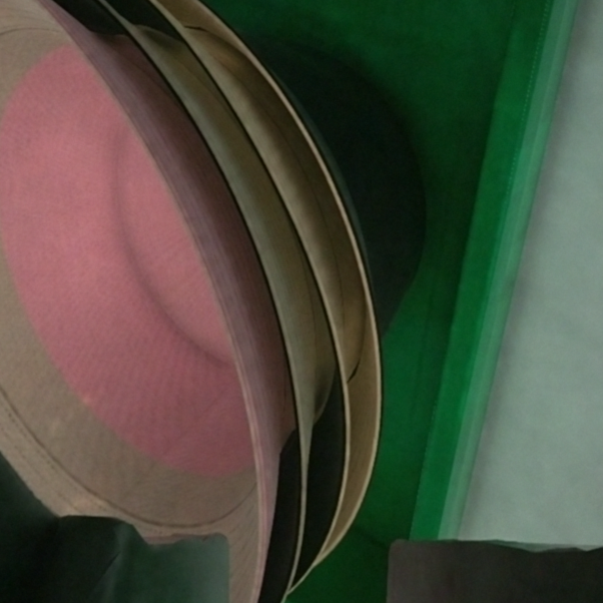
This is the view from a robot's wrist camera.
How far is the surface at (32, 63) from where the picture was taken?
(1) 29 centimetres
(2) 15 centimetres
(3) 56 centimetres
1
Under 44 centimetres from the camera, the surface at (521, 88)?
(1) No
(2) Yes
2
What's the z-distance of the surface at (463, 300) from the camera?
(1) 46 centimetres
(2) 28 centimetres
2
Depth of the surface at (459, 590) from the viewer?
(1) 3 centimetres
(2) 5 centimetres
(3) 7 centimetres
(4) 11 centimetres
3
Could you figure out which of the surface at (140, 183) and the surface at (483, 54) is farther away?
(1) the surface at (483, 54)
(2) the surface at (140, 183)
2
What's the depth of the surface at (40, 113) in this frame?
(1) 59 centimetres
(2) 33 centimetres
2
